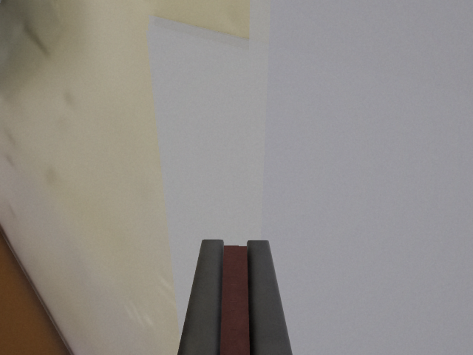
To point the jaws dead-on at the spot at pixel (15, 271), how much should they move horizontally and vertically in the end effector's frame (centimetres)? 12.5 cm left, then 12.5 cm down
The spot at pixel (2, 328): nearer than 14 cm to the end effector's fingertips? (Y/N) N
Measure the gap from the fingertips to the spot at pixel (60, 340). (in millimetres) approx. 221 mm
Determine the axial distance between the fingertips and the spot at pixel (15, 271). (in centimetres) approx. 14.6 cm
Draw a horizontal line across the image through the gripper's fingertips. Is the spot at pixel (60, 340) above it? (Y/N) N
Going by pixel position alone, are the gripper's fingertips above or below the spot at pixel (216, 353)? above
